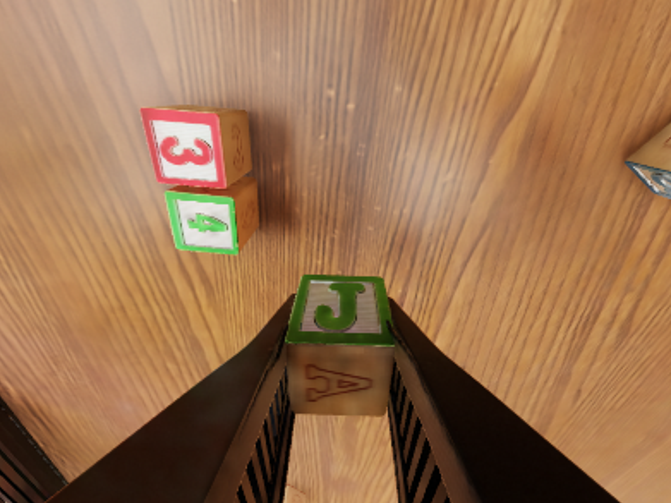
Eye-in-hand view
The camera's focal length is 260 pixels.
> Tell me by how much the surface at x=124, y=222 is farther from the camera than the wooden number block @ x=194, y=129. (Unit: centimetres)
5.8 centimetres.
> Is the surface at x=371, y=189 set back farther from the camera than the wooden alphabet block @ x=325, y=330? Answer yes or no.
Yes.
> What's the z-distance of the surface at x=45, y=79 from the camera, in centimetres?
11.6 centimetres.
> distance from the wooden alphabet block @ x=325, y=330 to the wooden number block @ x=194, y=129, in centimetres?
8.7 centimetres.
> Estimate the distance between the camera and the surface at x=69, y=9. (Unit: centimetres)
10.1 centimetres.
> The surface at x=290, y=136 to the surface at x=371, y=189, how far, in centimetres?
4.9 centimetres.
> Determine whether the surface at x=416, y=237 is positioned at a distance of less than 7.7 centimetres from the camera. Answer yes or no.
No.
